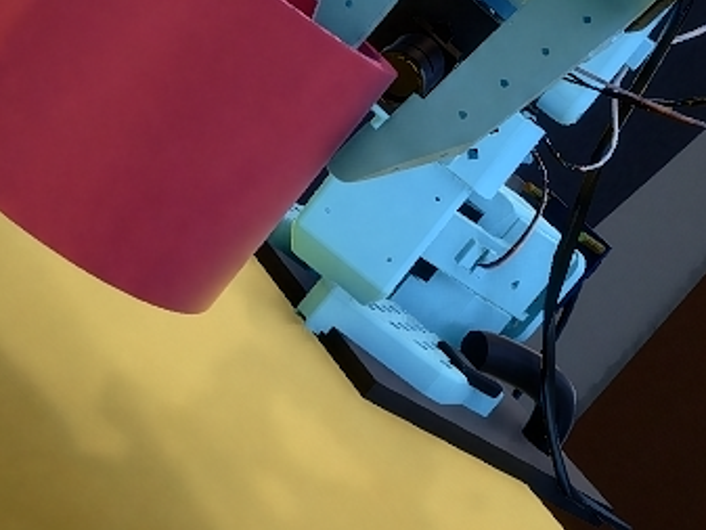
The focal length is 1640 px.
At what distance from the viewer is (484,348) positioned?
578 millimetres

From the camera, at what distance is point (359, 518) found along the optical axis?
0.425m

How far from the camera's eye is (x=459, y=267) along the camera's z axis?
58.7 cm

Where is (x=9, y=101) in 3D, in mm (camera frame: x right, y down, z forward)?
(-58, -27, 271)

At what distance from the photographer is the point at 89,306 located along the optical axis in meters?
0.413

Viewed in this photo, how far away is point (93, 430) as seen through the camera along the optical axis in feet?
1.138

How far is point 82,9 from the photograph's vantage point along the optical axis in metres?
0.268

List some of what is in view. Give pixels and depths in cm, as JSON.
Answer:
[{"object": "round pink container", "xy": [162, 170], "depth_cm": 27.6}]

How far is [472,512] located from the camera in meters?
0.508

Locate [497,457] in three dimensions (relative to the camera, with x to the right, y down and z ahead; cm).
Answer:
(4.9, 6.6, 57.6)

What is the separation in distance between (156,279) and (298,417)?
0.181 m

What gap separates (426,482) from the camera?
49.9 centimetres

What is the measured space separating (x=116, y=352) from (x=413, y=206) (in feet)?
0.529
